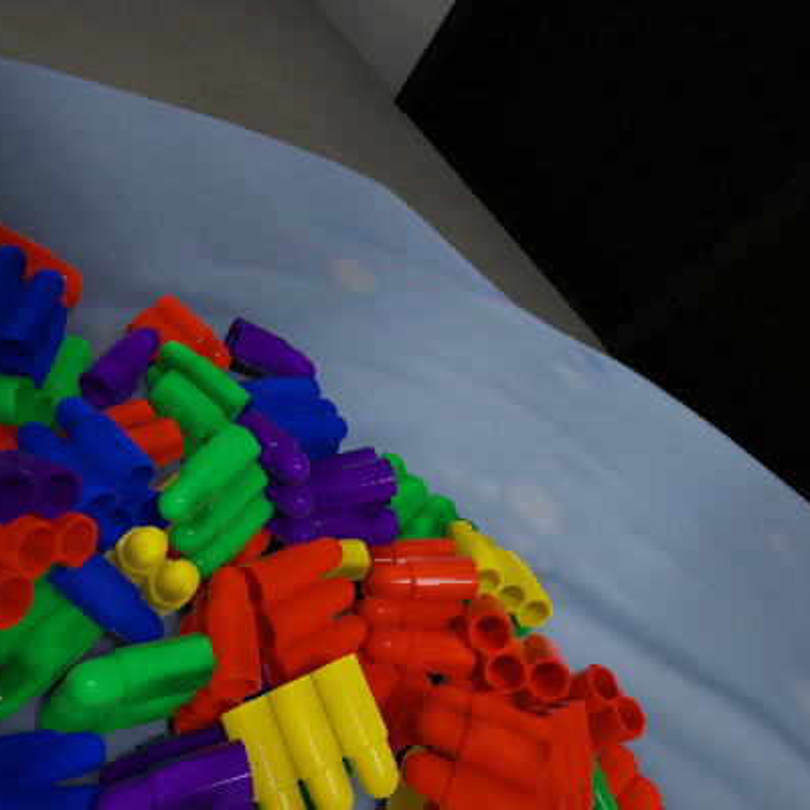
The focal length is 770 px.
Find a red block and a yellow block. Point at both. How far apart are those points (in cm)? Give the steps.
Red block: pixel (456, 723), depth ~ 22.9 cm
Yellow block: pixel (282, 738), depth ~ 22.0 cm
Difference across the image ~ 5.1 cm
Depth difference = 22.9 - 22.0 = 0.9 cm
Total distance = sqrt(difference across the image**2 + depth difference**2) = sqrt(5.1**2 + 0.9**2) = 5.2 cm
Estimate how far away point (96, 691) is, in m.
0.197
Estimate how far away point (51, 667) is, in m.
0.217
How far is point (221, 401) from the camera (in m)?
0.292
